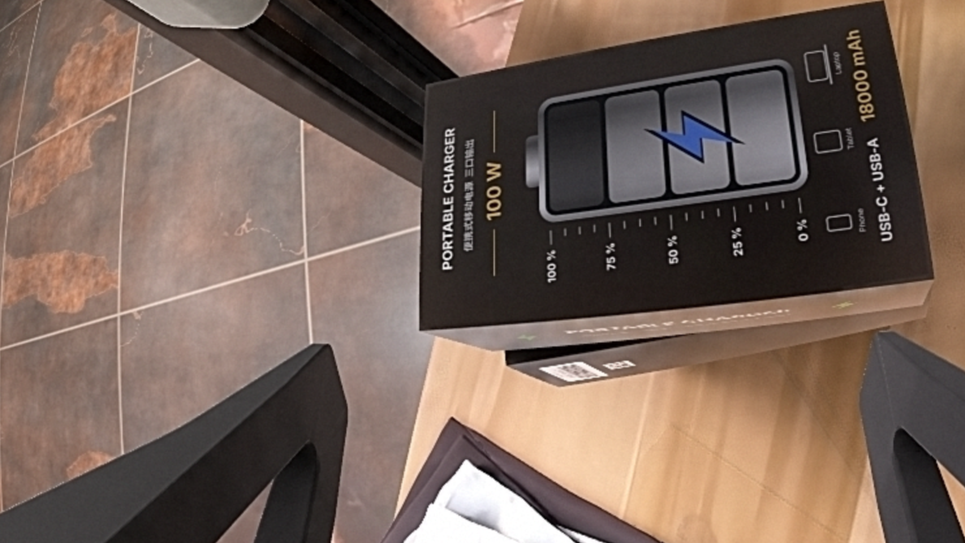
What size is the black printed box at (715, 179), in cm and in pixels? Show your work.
Real span ≈ 17.9 cm
Edge pixels: (420, 221), (914, 151)
Apparent span = √((914 - 420)² + (221 - 151)²) = 499 px
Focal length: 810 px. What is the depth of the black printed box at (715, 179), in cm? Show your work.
Depth = focal length × real span / apparent span = 810 × 17.9 / 499 = 29.1 cm
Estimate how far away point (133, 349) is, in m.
1.625
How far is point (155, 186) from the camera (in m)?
1.745
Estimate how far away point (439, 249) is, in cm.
29.5
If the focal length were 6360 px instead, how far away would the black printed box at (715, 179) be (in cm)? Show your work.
Depth = focal length × real span / apparent span = 6360 × 17.9 / 499 = 228.1 cm
